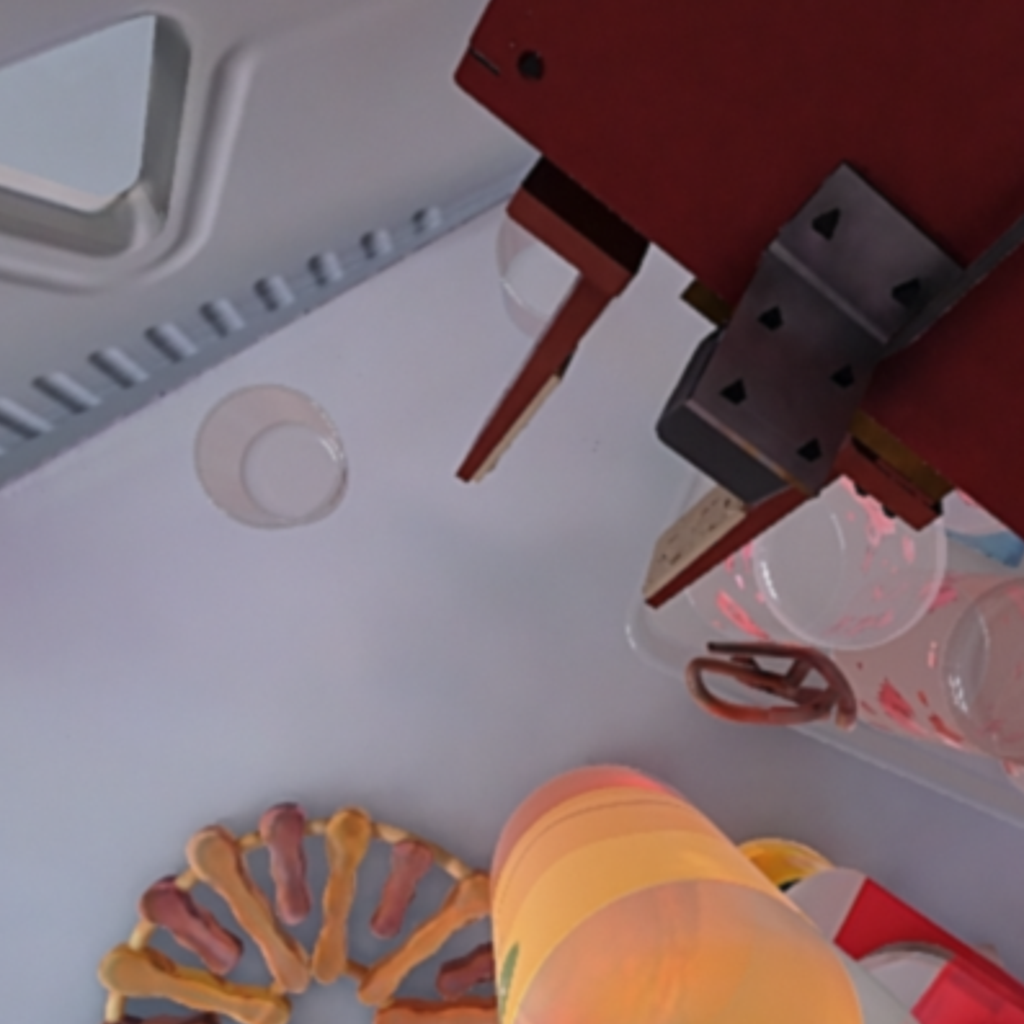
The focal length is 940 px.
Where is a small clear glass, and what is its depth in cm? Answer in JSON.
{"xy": [251, 450], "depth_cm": 33.5}
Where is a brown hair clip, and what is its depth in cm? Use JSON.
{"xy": [839, 687], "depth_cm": 33.7}
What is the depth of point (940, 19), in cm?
13.3
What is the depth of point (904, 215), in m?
0.151
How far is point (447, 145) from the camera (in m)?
0.326
